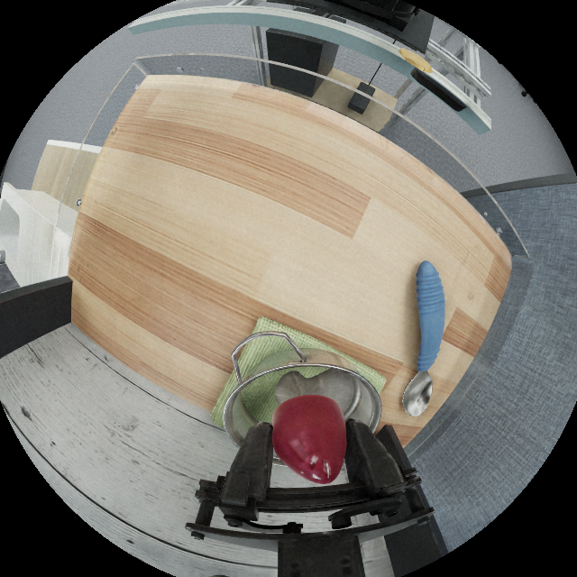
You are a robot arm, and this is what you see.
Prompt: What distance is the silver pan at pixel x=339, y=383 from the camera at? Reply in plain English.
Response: The silver pan at pixel x=339, y=383 is at a depth of 13.6 centimetres.

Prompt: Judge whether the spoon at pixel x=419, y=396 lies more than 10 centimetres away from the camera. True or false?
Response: true

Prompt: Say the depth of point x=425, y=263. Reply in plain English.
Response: Relative to the camera, point x=425, y=263 sits at a depth of 12.2 centimetres.

